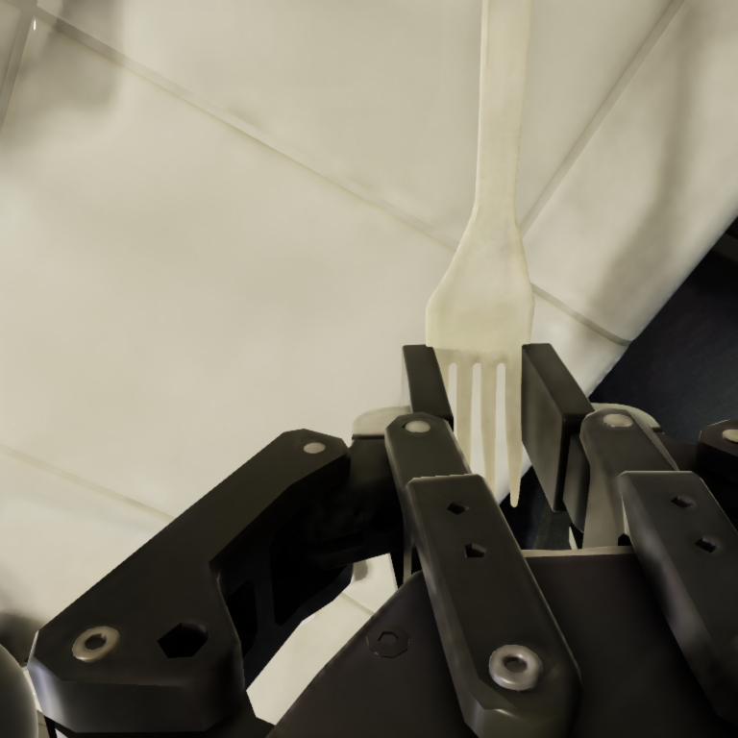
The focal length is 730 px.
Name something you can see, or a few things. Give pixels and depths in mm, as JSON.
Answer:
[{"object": "plastic fork", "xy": [480, 267], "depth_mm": 154}]

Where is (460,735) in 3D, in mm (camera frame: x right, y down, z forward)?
(9, 37, 73)

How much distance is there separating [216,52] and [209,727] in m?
0.180

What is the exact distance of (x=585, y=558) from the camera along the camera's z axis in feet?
0.324

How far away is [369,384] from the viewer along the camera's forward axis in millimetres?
255

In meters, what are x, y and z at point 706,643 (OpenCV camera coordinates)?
(0.035, 0.028, 0.075)

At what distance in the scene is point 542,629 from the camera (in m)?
0.077

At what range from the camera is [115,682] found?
0.077 metres

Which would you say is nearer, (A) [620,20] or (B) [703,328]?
(A) [620,20]

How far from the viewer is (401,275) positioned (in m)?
0.235

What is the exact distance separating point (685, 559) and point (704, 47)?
0.166m

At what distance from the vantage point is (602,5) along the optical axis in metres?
0.195

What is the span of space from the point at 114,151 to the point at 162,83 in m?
0.026

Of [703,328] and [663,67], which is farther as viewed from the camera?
[703,328]

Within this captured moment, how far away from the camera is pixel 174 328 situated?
24.7 centimetres

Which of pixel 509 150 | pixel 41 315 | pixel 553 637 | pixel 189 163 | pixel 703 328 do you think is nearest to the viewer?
pixel 553 637

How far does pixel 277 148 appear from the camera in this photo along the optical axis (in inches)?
8.54

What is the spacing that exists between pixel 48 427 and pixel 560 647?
23.9cm
